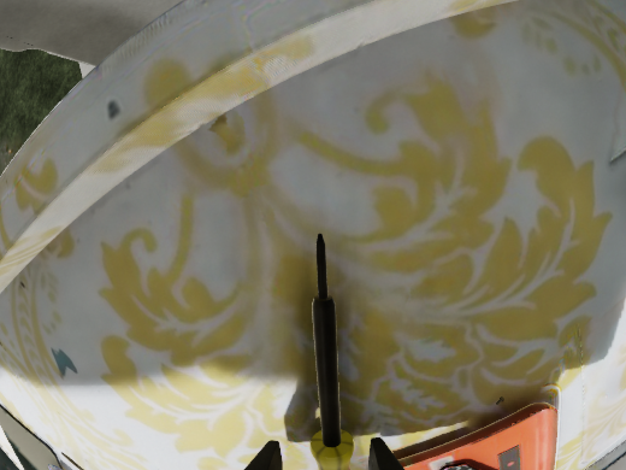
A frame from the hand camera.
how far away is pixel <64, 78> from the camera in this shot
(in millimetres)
Roughly 675 mm from the viewpoint.
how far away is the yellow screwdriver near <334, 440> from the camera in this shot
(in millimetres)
Roughly 81 mm from the viewpoint.
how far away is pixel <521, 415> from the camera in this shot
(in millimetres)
Roughly 80 mm from the viewpoint.
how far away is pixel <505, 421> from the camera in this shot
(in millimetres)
Roughly 82 mm from the viewpoint.
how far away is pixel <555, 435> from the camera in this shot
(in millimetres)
Roughly 80 mm from the viewpoint.
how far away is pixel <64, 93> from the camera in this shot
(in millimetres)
Roughly 685 mm from the viewpoint.
